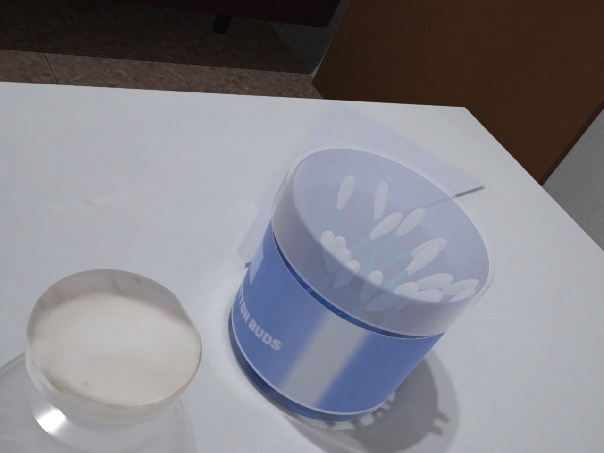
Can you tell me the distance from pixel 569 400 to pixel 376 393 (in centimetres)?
12.5

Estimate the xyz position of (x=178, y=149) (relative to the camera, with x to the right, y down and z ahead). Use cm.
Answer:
(-6.2, -3.8, 35.2)

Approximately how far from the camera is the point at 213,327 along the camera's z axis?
0.276m

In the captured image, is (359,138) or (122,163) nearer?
(122,163)

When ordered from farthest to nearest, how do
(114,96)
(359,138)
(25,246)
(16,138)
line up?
1. (359,138)
2. (114,96)
3. (16,138)
4. (25,246)

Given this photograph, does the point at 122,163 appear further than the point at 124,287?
Yes

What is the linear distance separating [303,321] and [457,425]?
9.8 centimetres

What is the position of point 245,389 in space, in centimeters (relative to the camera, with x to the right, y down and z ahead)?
(-2.1, 6.0, 26.0)

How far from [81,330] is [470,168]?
0.379 metres

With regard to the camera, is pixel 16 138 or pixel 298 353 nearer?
pixel 298 353

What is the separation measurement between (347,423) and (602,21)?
4.818 ft

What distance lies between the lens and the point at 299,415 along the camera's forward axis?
0.858 ft

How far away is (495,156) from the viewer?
0.494 m

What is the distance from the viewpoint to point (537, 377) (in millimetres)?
333

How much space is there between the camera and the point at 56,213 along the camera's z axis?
28.7 cm

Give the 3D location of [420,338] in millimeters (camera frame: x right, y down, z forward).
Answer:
(39, 37, 234)

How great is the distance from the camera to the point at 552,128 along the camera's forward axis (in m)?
1.609

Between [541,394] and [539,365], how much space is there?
0.061 ft

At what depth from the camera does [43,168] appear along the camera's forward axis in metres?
0.303

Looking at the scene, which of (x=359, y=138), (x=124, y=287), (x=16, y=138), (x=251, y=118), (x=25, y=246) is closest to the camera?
(x=124, y=287)

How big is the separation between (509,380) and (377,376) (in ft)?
0.350

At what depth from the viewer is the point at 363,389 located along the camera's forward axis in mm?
249

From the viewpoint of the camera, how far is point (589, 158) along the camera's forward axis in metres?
1.575
